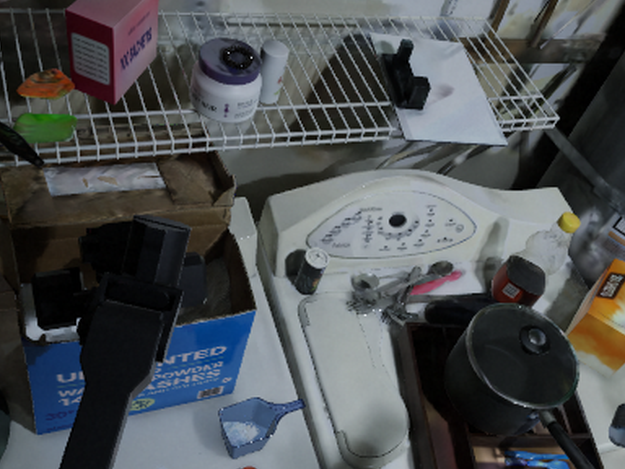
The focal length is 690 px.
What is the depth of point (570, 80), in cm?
174.9
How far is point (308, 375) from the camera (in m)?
1.17
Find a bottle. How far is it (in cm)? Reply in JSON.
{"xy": [526, 280], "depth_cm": 131.9}
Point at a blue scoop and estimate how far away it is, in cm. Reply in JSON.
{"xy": [257, 422], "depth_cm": 108.9}
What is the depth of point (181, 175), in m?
1.01
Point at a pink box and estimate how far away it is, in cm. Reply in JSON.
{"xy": [122, 31], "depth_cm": 93.9}
